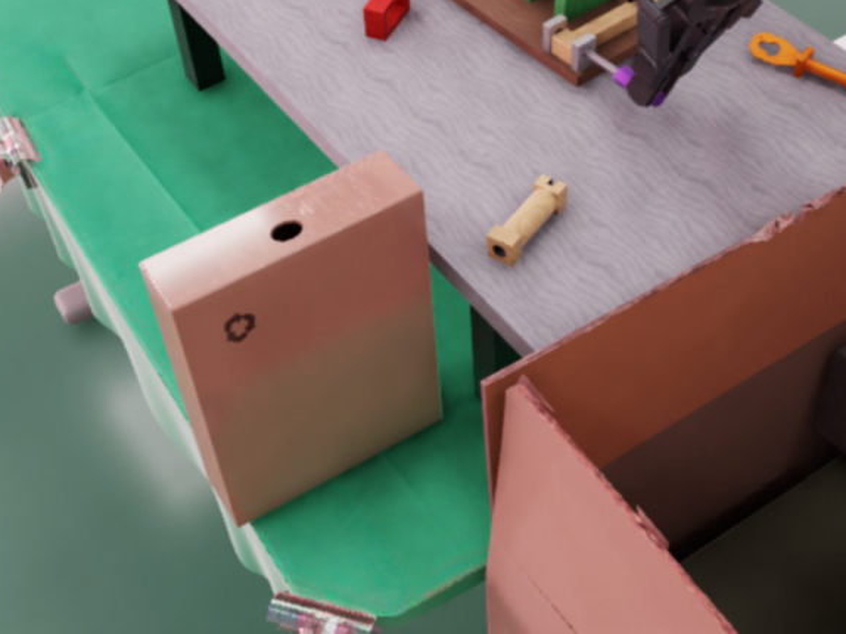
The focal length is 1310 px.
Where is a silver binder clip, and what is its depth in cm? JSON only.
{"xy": [18, 143], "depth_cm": 126.5}
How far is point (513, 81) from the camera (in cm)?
101.3
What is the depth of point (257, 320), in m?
0.827
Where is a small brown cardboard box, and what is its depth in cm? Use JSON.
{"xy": [302, 373], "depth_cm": 88.4}
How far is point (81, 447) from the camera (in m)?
1.861
